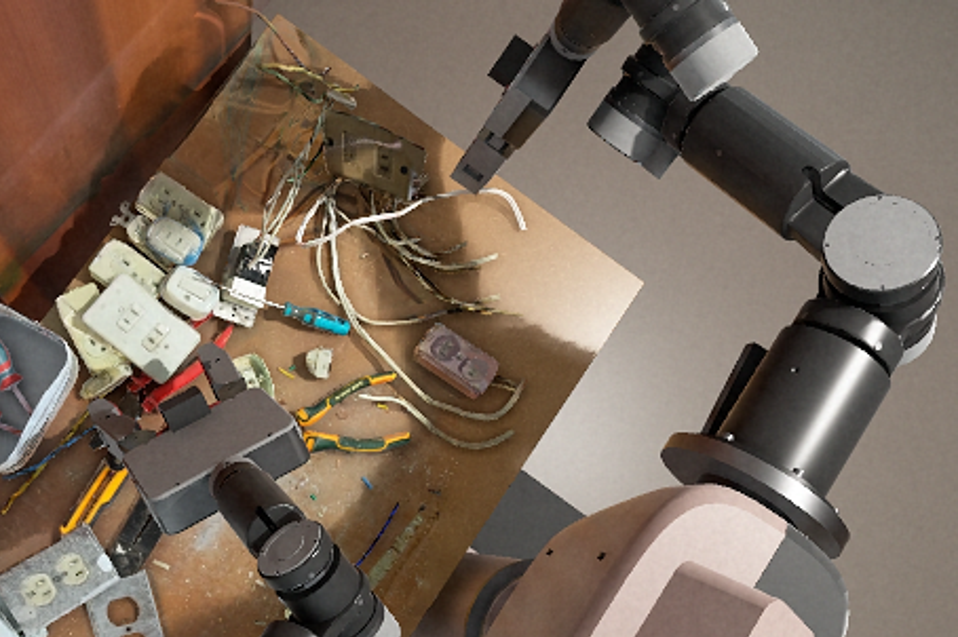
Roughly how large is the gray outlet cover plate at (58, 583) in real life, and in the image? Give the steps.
Actual size ~ 11.4 cm
Edges: (8, 609), (103, 552)
Size in the image = sqrt((103 - 8)**2 + (609 - 552)**2) = 111 px
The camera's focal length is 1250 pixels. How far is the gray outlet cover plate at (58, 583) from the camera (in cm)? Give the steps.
Depth = focal length * actual size / size in the image = 1250 * 11.4 / 111 = 128.4 cm
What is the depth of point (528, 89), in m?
1.064
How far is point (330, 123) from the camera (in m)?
1.390
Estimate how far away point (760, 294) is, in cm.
234.8
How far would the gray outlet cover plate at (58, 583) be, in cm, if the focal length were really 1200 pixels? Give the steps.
Depth = focal length * actual size / size in the image = 1200 * 11.4 / 111 = 123.2 cm
